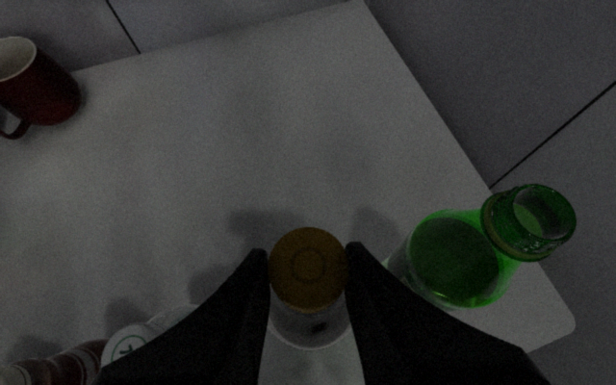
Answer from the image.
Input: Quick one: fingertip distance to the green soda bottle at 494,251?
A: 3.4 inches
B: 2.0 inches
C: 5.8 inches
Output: A
